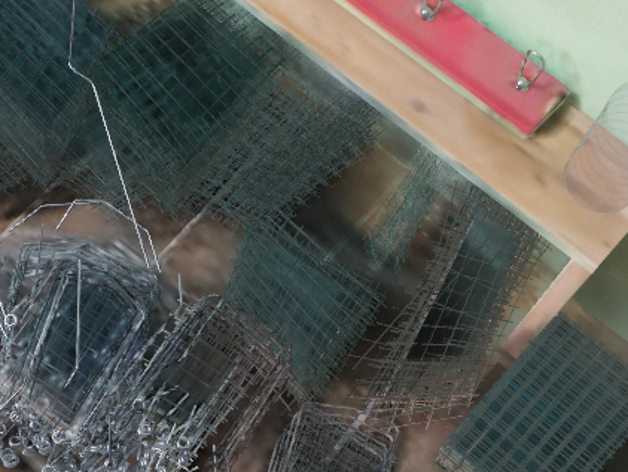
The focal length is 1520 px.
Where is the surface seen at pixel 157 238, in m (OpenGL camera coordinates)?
(-0.114, -0.002, -1.102)

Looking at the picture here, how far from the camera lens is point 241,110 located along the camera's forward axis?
3.447 feet

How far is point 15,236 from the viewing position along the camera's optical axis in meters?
1.086

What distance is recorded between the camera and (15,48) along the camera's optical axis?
3.410ft

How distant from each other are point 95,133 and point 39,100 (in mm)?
54

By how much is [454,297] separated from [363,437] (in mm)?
121

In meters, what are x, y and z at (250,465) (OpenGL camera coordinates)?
(-0.044, -0.159, -1.046)

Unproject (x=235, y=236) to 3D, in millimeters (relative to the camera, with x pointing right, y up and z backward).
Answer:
(-57, 0, -1112)

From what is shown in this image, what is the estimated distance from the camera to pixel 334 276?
104.0cm

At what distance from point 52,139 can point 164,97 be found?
0.080 m

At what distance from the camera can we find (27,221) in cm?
109.2

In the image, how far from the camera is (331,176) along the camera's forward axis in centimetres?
113.4

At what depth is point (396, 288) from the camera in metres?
1.116

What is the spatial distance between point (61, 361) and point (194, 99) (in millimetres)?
198

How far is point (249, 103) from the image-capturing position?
40.54 inches

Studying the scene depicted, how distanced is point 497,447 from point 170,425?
222 mm

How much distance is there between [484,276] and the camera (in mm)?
1043
